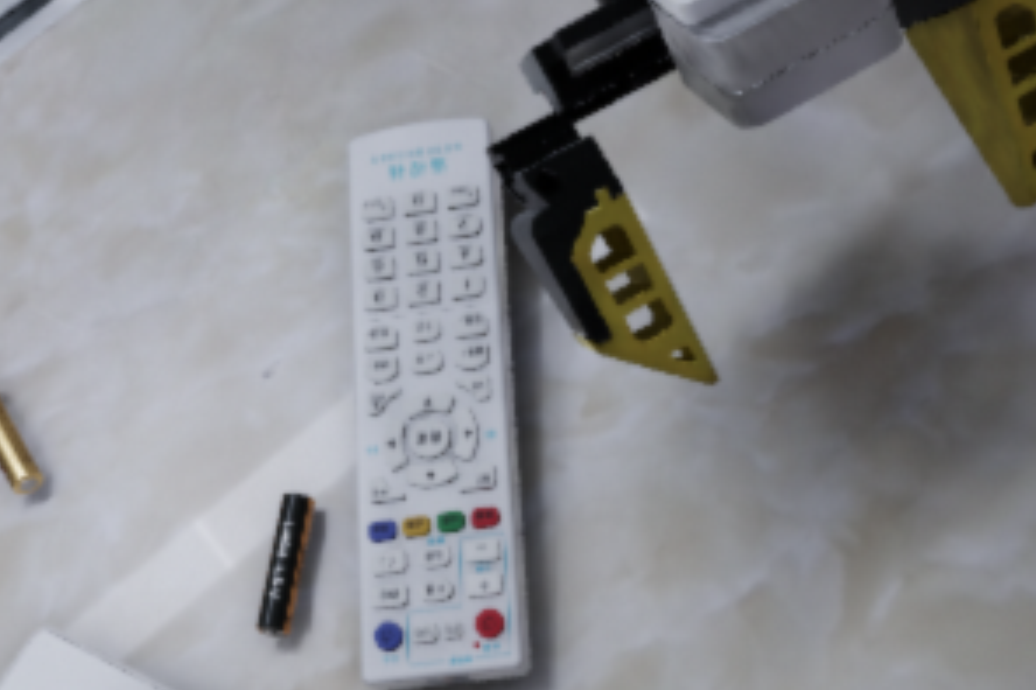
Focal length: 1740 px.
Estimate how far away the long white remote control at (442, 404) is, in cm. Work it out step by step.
Actual size ≈ 5.0 cm
Edge pixels: (354, 409), (514, 400)
Apparent size = √((514 - 354)² + (409 - 400)²) = 160 px
Distance from the camera = focal length · actual size / apparent size = 1740 · 5.0 / 160 = 54.4 cm
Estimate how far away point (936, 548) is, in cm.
50.2
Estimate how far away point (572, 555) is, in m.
0.52
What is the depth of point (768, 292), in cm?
54.5
